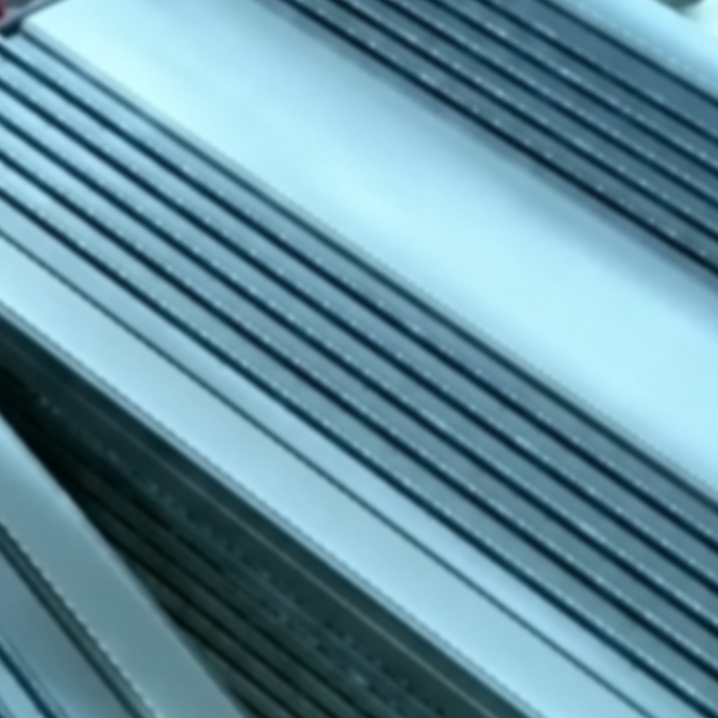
- Where along the depth axis is the point at (413,570), counting from the camera (mm)? Write numbers in words.
- four hundred fifty-nine millimetres
- What is the direct line distance between the point at (14,386) and the point at (342,226) (mm)? Write numbers in words.
- fifty-one millimetres
- Tell me the distance from the viewpoint to the point at (169,204). [mm] Write numbers in words.
- five hundred sixteen millimetres
- what is distance between the point at (410,418) and the point at (413,570)
[mm] Write numbers in words.
- thirty-one millimetres
- distance from the point at (592,705) to the point at (220,407) (mm)? Write numbers in words.
- seventy millimetres
